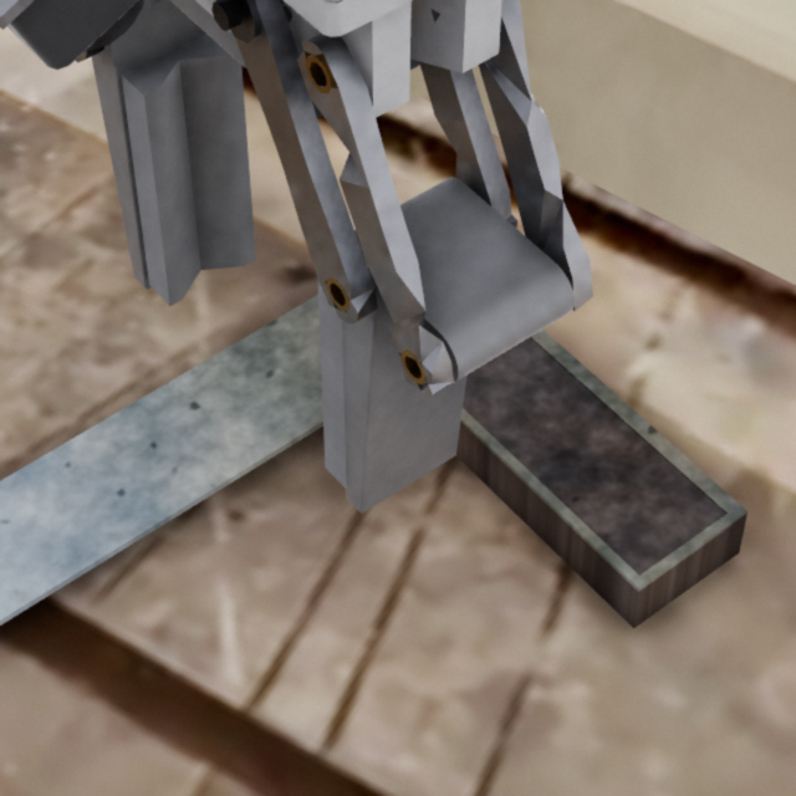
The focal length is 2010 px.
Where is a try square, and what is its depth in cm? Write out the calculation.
Position in the image: (643, 483)
Edges: (535, 533), (645, 420)
Size in pixels = √((645 − 535)² + (533 − 420)²) = 158 px
Physical size ≈ 3.0 cm
Distance = focal length × physical size ÷ size in pixels = 2010 × 3.0 ÷ 158 = 38.2 cm
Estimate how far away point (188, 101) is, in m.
0.373
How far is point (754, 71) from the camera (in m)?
0.358
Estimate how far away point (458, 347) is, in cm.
30.5
